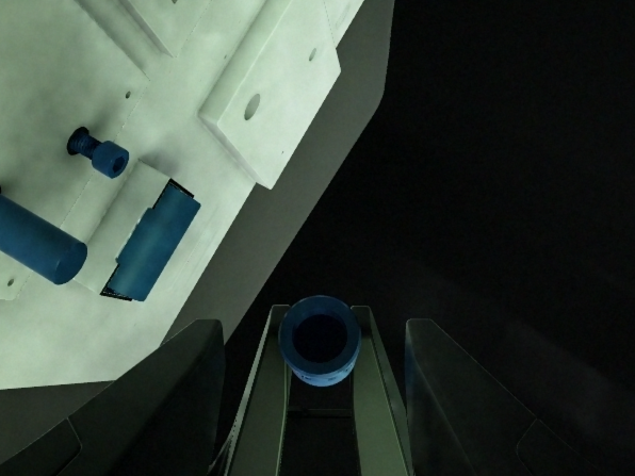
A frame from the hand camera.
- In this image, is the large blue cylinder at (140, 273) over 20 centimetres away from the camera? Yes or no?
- yes
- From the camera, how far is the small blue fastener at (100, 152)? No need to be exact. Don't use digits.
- twenty-seven centimetres
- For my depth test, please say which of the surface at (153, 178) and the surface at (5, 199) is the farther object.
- the surface at (153, 178)
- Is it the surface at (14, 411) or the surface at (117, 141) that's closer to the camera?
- the surface at (117, 141)
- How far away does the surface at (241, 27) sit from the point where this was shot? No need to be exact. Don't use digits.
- thirty-eight centimetres
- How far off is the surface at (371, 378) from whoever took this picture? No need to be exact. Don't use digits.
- fourteen centimetres
